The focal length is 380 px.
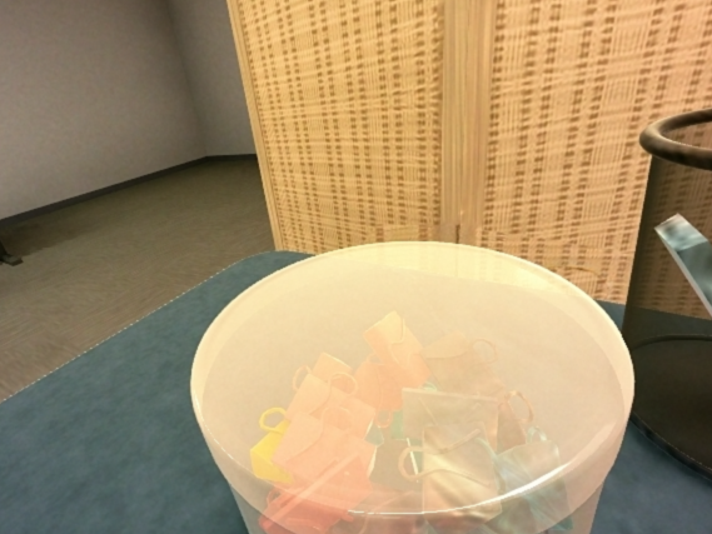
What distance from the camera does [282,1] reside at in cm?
64.5

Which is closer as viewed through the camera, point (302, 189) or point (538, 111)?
point (538, 111)

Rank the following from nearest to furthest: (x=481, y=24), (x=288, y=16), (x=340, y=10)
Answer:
(x=481, y=24) < (x=340, y=10) < (x=288, y=16)

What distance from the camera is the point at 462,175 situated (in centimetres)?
56.5

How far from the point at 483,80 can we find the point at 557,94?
0.337 feet

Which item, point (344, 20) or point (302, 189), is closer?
point (344, 20)

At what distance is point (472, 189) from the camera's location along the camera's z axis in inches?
22.65

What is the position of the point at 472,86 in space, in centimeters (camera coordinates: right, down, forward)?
(14.6, -23.3, 51.2)

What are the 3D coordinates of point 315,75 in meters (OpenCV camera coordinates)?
(-0.073, -0.335, 0.664)

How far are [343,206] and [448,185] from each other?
0.764 ft

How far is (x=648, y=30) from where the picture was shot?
51.1 centimetres

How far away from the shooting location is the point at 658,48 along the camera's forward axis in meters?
0.521

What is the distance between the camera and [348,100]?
641 mm

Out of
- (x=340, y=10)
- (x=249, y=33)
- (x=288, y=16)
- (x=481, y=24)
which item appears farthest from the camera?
(x=249, y=33)

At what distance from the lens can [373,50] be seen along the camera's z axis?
1.889ft

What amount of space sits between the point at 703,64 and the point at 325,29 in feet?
1.669

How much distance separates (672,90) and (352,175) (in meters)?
0.451

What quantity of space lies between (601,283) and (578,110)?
28.8cm

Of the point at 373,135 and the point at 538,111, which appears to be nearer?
the point at 538,111

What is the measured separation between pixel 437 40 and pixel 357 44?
0.446ft

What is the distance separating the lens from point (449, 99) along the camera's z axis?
0.530m

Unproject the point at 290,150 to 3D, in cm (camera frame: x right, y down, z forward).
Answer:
(-13.8, -24.3, 78.5)

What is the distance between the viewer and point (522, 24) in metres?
0.490
